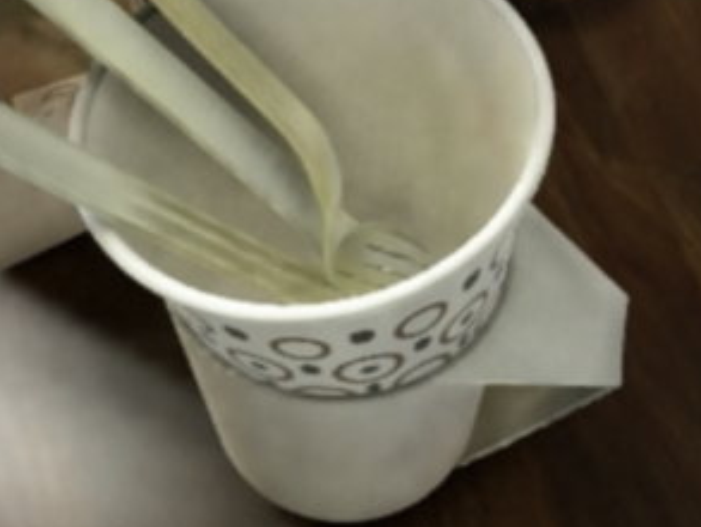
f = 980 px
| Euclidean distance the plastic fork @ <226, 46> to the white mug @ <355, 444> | 9 cm |
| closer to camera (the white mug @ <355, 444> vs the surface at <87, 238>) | The white mug @ <355, 444> |
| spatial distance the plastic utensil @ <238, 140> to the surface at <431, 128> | 5 cm |
